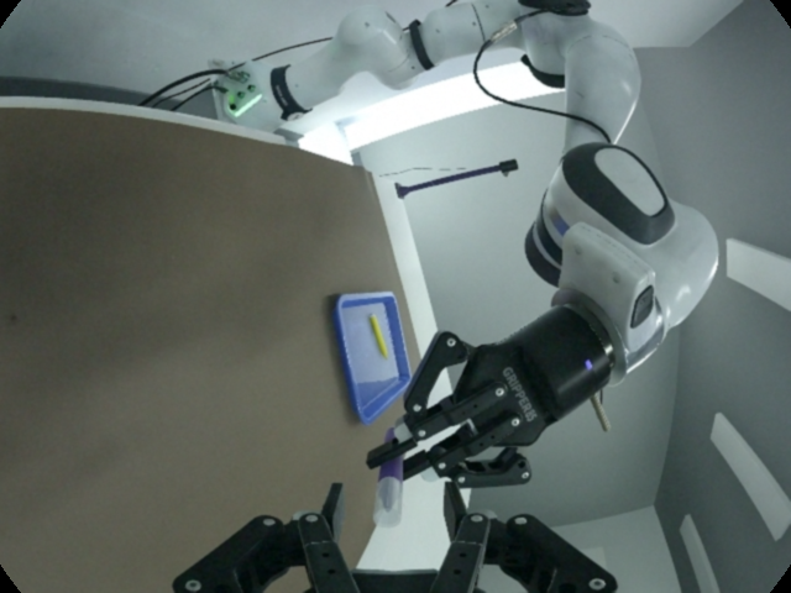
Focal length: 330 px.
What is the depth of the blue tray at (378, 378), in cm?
72.3
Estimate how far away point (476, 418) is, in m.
0.205
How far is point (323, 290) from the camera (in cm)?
62.0
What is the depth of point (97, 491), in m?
0.167
